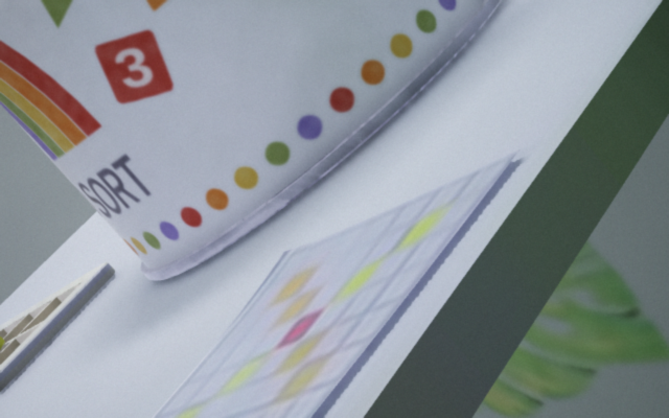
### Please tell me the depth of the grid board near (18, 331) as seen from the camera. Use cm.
65 centimeters or so.

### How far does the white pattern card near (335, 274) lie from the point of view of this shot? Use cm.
Looks like 34 centimeters.

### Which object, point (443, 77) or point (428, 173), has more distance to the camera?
It's point (443, 77).

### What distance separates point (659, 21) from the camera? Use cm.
Approximately 34 centimeters.

